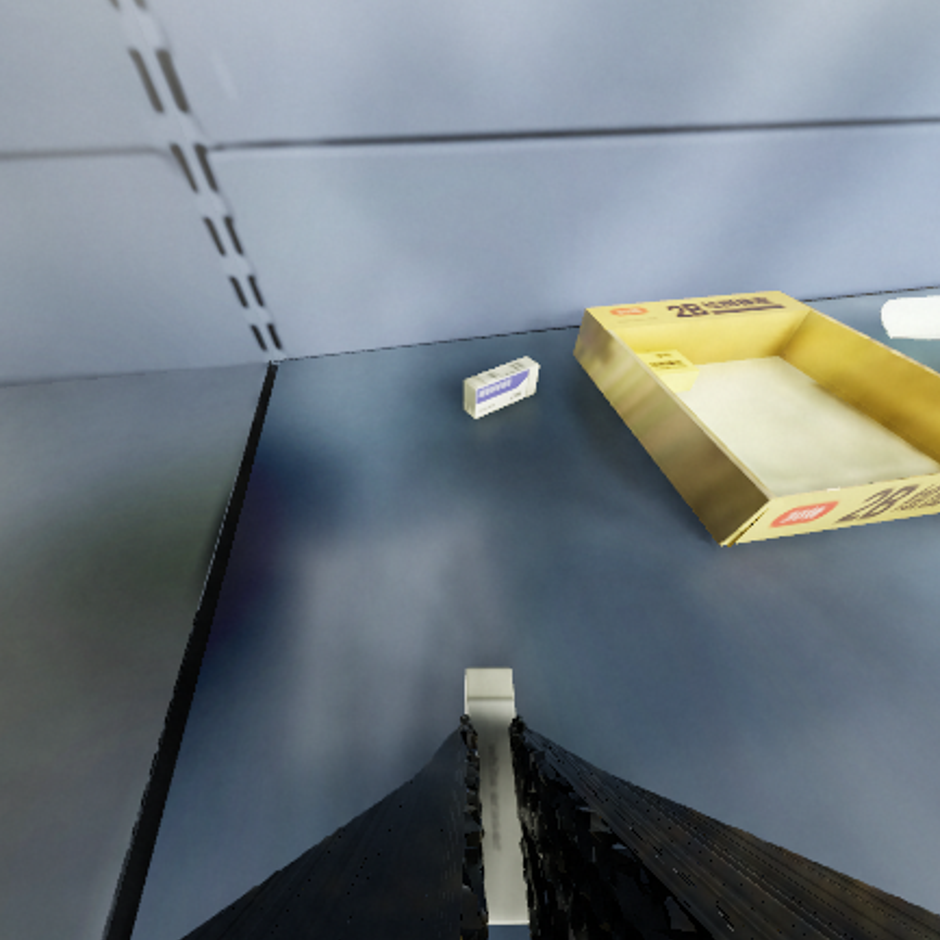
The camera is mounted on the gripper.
Prompt: Approach-axis distance from fingertips to the yellow display box seen at <817, 398>, please. Use cm. Digits only.
Response: 12

Prompt: Is the white eraser seen at <515, 387> beyond where the jaws end up after a 24 cm advance along their pointing direction?
Response: no

Prompt: What left-right shift would put the TCP in line with the yellow display box seen at <817, 398> in cm? Digits only. Use signs: + is right.
Response: 19

Prompt: Could you work out how far sideways the hand has to go to line up with the white eraser seen at <515, 387> in cm? Digits only. Positive means right.
Response: 2

